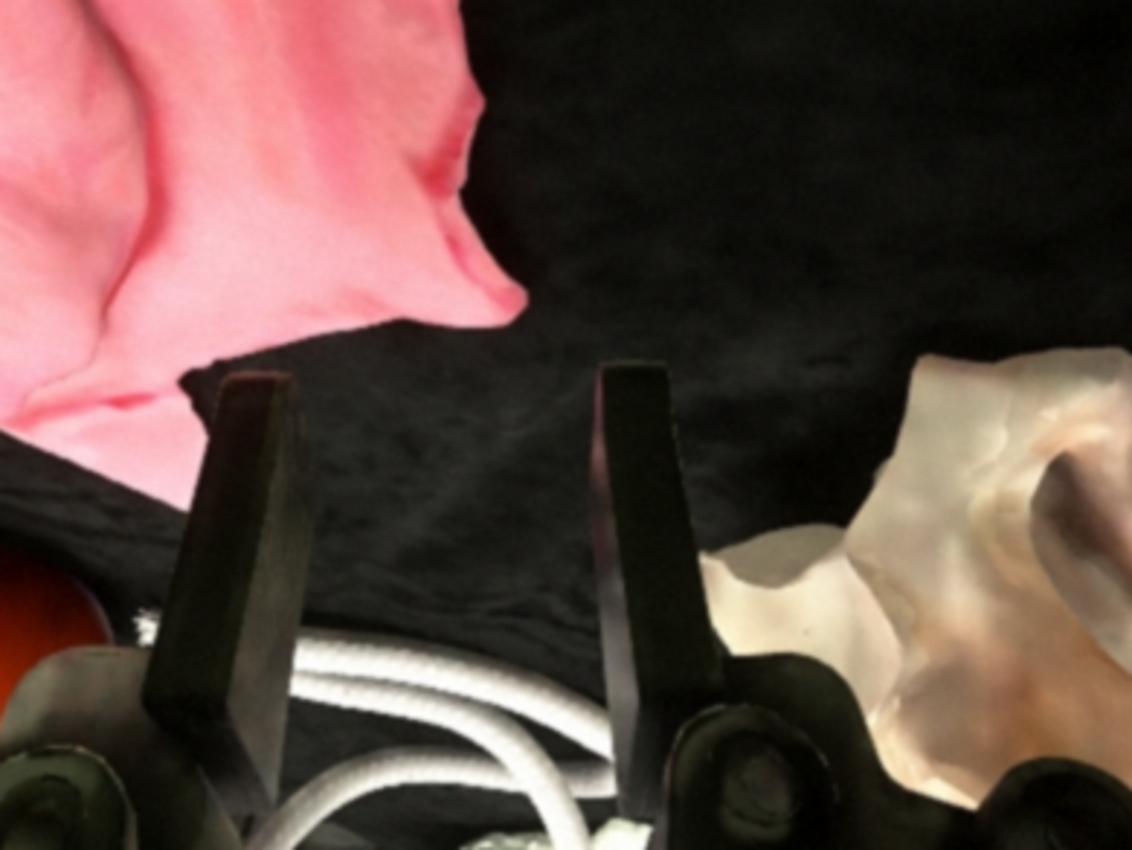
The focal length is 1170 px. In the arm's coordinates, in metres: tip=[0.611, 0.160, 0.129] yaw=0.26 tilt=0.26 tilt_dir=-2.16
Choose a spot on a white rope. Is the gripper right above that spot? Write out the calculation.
White rope: pixel (457, 686)
Going straight down, the gripper lands at: (547, 56)
Gap right in the image ≈ -0.020 m
Gap up in the image ≈ -0.231 m
Image right, in the arm's axes = (cos(yaw), sin(yaw)) = (cos(0.26), sin(0.26)) = (0.966, 0.257)
Image up, in the arm's axes = (-sin(yaw), cos(yaw)) = (-0.257, 0.966)
Move = gap right * image right + gap up * image up = -0.020 * (0.966, 0.257) + (-0.231) * (-0.257, 0.966) = (0.040, -0.228) m
New position = tip + move = (0.611, 0.160) + (0.040, -0.228) = (0.651, -0.068) m
Length of the move = sqrt(0.040^2 + (-0.228)^2) = 0.231 m
Lined up (within 0.02 m)? 0.231 >= 0.02, so no
